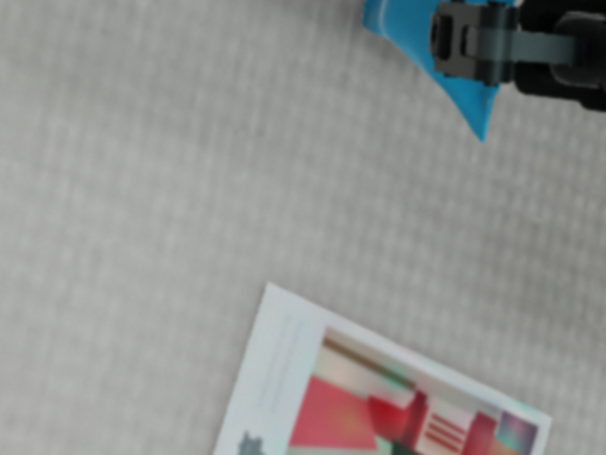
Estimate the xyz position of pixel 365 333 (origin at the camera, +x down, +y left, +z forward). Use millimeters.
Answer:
(42, -25, 831)

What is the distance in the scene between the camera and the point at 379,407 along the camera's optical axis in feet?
2.723

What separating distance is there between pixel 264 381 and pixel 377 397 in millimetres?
52

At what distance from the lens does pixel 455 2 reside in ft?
2.272

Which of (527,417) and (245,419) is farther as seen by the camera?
(527,417)

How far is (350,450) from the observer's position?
821mm

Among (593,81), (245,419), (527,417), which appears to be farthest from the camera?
(527,417)

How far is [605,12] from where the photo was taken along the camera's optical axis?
2.246 ft

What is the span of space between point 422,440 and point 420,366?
0.030 metres

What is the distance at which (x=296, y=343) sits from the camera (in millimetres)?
815

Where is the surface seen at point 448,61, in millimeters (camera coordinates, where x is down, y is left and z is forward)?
(-55, -48, 697)

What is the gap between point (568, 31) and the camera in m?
0.665

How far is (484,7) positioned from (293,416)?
0.701 feet

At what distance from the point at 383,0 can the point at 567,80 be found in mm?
183

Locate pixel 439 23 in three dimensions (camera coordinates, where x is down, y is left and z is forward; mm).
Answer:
(-69, -46, 711)

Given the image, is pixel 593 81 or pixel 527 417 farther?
pixel 527 417

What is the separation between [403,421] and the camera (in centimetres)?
83.5

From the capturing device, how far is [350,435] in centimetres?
82.2

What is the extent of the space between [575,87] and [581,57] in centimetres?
2.7

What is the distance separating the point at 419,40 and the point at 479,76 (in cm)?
14.3

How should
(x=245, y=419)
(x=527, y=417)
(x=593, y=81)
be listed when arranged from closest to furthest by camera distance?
(x=593, y=81) < (x=245, y=419) < (x=527, y=417)

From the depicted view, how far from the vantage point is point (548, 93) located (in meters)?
0.702
